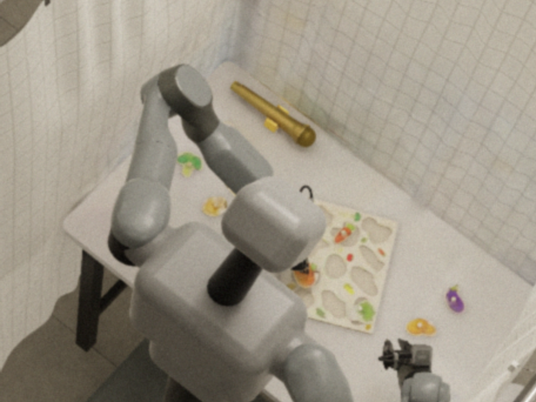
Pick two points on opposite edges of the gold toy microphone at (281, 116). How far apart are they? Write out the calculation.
True span ≈ 22.2 cm
Edge pixels: (243, 84), (312, 143)
Span in the image = √((312 - 243)² + (143 - 84)²) = 91 px
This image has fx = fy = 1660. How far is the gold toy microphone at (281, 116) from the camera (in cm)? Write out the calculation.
Depth = focal length · true span / span in the image = 1660 · 22.2 / 91 = 405.0 cm
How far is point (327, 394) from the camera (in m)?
3.053
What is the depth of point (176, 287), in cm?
306.0
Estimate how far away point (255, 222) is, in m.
2.783
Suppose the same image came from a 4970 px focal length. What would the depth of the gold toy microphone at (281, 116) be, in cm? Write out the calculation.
Depth = focal length · true span / span in the image = 4970 · 22.2 / 91 = 1212.5 cm
